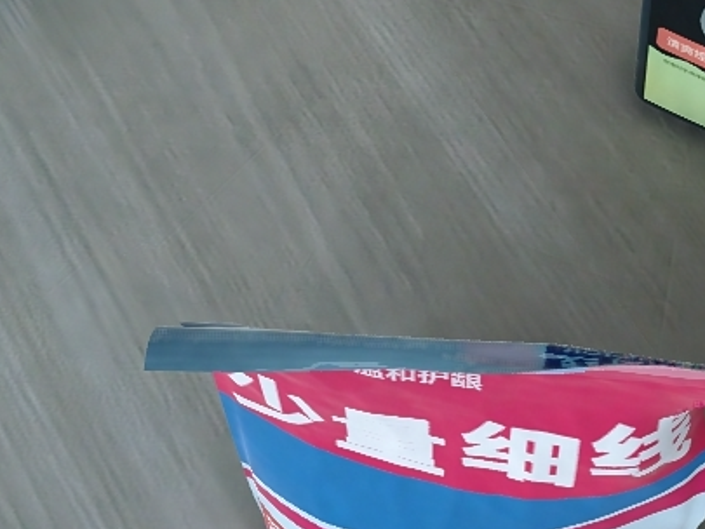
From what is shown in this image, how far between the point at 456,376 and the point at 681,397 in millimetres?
53

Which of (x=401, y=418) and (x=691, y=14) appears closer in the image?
(x=401, y=418)

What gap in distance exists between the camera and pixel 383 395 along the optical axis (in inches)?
21.06

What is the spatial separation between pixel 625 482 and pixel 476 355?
0.285 ft

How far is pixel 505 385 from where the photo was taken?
51.5 centimetres

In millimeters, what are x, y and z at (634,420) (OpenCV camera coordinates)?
(68, 38, 522)

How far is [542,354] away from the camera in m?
0.484

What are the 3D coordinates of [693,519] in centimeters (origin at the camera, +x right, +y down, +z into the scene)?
(9.2, 6.9, 58.4)

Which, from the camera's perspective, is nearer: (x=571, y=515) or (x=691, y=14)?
(x=571, y=515)

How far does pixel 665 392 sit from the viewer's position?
0.506 m

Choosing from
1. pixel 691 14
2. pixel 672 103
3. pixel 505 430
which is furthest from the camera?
pixel 672 103

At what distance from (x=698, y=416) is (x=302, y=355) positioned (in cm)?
11.4

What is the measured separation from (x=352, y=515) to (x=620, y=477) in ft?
0.282

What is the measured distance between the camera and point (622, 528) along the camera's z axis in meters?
0.581

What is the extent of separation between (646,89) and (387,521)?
0.631 feet

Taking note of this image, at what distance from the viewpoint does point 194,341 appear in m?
0.496

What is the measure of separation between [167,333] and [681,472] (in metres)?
0.145

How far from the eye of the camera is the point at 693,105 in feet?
2.297

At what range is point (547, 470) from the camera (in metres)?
0.550

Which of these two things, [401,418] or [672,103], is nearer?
[401,418]

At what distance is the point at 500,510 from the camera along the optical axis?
575mm

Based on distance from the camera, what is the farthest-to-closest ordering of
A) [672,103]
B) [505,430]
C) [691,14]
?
[672,103], [691,14], [505,430]

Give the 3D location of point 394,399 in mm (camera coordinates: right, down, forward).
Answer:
(10, 33, 536)
